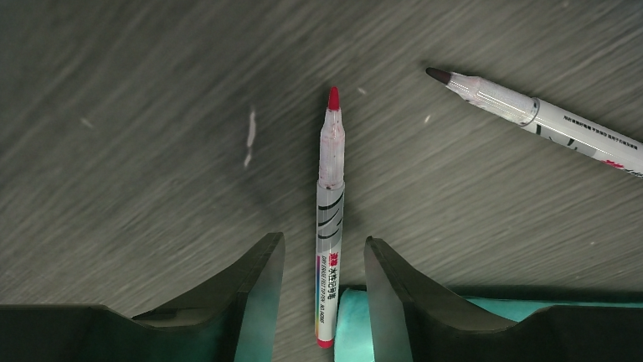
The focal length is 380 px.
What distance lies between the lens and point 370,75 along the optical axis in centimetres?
12.0

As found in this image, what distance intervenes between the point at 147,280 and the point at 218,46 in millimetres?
119

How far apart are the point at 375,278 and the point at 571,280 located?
0.11 metres

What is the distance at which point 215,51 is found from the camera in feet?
0.38

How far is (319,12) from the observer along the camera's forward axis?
0.358 ft

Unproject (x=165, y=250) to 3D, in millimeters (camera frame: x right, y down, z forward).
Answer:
(-69, 30, 167)

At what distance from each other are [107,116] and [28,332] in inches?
4.51

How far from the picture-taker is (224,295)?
0.08 metres

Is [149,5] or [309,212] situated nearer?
[149,5]

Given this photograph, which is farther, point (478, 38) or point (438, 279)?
point (438, 279)

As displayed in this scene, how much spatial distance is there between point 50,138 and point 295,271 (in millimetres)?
108

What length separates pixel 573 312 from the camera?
1.38 inches

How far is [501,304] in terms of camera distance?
168 millimetres

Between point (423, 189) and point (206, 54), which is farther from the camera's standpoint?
point (423, 189)

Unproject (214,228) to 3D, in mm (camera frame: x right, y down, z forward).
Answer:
(-45, 20, 159)

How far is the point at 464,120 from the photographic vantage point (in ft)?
0.42

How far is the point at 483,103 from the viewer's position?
0.12 m
